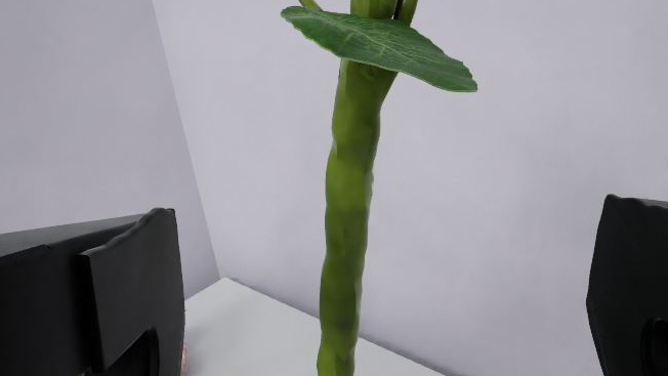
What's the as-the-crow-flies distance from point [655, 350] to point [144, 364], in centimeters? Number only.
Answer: 4.8
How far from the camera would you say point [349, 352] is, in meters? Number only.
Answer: 0.118
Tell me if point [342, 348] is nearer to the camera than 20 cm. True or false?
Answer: true
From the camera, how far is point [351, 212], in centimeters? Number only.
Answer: 10.7
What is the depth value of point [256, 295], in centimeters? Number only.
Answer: 89.9
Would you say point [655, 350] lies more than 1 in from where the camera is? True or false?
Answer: true
